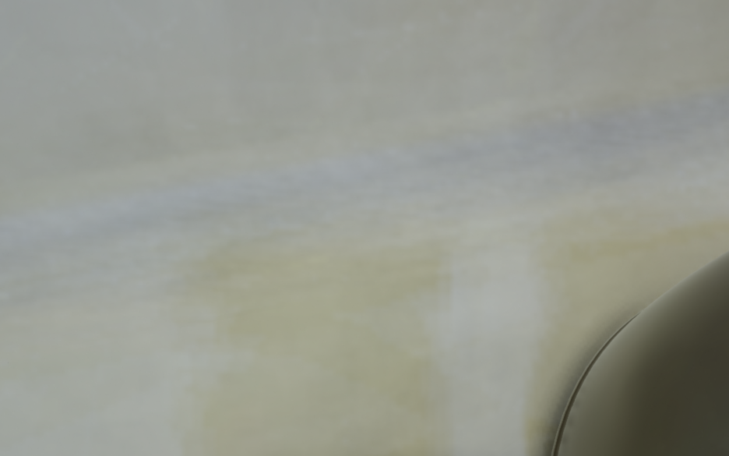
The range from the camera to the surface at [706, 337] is 12.4cm.
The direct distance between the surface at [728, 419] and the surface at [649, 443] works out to 2.0cm.
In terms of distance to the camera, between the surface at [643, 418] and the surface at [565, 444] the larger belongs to the surface at [565, 444].
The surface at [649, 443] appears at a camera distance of 12.4cm.
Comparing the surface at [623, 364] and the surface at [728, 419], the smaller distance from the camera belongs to the surface at [728, 419].
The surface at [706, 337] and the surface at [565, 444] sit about 6.6cm from each other.
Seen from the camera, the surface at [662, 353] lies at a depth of 13.5cm.
